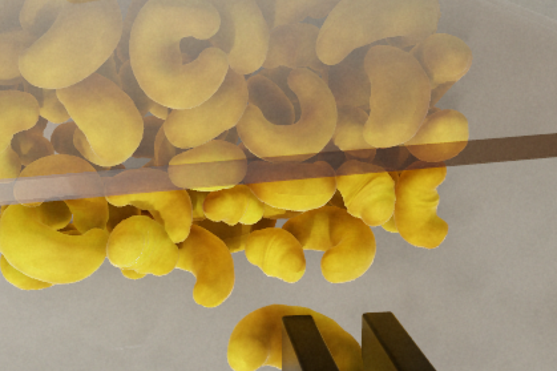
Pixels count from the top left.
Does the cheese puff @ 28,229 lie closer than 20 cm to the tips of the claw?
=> Yes
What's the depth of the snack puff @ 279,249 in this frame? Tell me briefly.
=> Along the camera's viewing axis, the snack puff @ 279,249 is 23 cm out.
